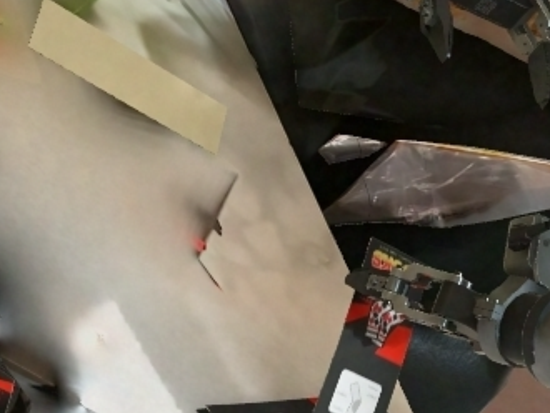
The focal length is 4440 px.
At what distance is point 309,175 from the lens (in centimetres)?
346.8

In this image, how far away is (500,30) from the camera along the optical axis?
353.8 cm

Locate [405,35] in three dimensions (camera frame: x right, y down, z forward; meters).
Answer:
(0.103, -0.135, 3.498)

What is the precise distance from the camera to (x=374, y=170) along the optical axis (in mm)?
3469

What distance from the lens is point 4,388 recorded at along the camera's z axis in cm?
296.1

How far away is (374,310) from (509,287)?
0.137 meters

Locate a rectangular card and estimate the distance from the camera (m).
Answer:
(372, 372), 3.114 m

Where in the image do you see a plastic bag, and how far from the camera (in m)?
(475, 189), 3.487 m

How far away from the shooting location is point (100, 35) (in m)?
3.361

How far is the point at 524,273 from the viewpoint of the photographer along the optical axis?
3017mm

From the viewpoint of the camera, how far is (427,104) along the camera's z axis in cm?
351.8

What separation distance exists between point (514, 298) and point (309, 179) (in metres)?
0.492

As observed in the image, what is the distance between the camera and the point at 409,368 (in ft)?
11.514

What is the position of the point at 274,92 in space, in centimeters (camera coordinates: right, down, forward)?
(-0.1, -9.0, 350.7)
